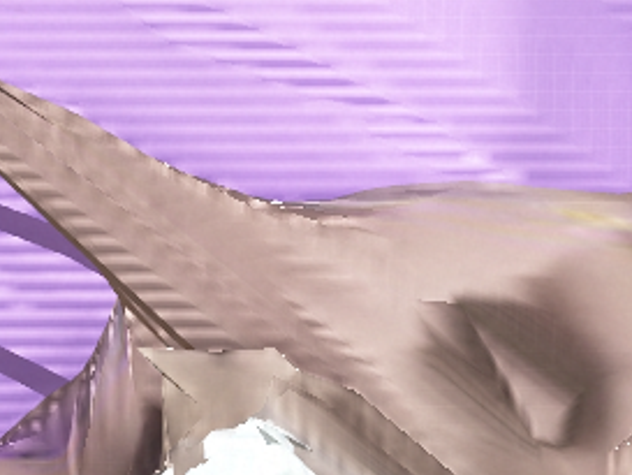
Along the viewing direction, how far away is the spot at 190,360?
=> 381 millimetres or so.
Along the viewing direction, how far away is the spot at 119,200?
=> 383 millimetres or so.
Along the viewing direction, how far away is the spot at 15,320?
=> 410 millimetres or so.
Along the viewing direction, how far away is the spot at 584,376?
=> 404 millimetres or so.
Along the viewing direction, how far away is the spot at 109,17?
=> 390 millimetres or so.
